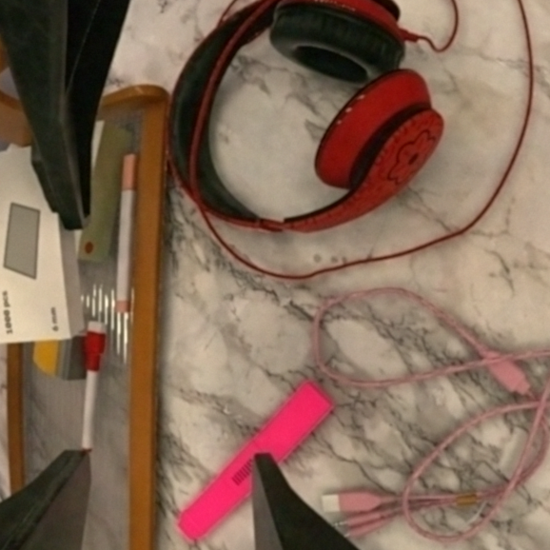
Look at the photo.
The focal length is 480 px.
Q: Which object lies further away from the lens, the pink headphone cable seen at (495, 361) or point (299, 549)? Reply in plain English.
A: Of the pink headphone cable seen at (495, 361) and point (299, 549), the more remote from the camera is the pink headphone cable seen at (495, 361).
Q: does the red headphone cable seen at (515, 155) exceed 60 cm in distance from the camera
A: No.
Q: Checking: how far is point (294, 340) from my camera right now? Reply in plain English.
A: Point (294, 340) has a depth from the camera of 32.8 cm.
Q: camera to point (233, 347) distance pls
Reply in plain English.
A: Seen from the camera, point (233, 347) lies at a depth of 34.6 cm.
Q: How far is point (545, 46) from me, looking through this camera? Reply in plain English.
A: Seen from the camera, point (545, 46) lies at a depth of 27.3 cm.
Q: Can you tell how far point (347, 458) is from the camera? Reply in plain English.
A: Seen from the camera, point (347, 458) lies at a depth of 30.3 cm.
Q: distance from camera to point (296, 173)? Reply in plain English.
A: The camera depth at point (296, 173) is 34.0 cm.
